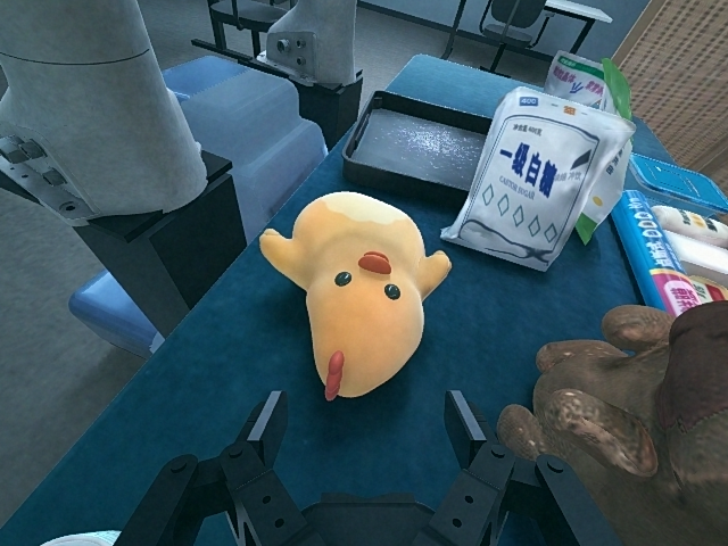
depth of the yellow toy at (x=367, y=327) 196 mm
How much distance separates the camera from the spot at pixel (x=577, y=85)? 506 mm
Is the spot at pixel (x=347, y=423) less than 100 mm from the camera? Yes or no? No
What distance is the spot at pixel (x=157, y=113) from the camera at? 287 mm
The spot at pixel (x=114, y=319) is how far from the yellow toy at (x=367, y=327)? 784 mm
what is distance of the spot at pixel (x=314, y=25) to the camera 565 mm
How much distance lies between the spot at pixel (x=577, y=85) and the spot at pixel (x=347, y=423), point to point? 646 mm
The spot at pixel (x=114, y=319) and the spot at pixel (x=416, y=263): which one is nearer to the camera? The spot at pixel (x=416, y=263)
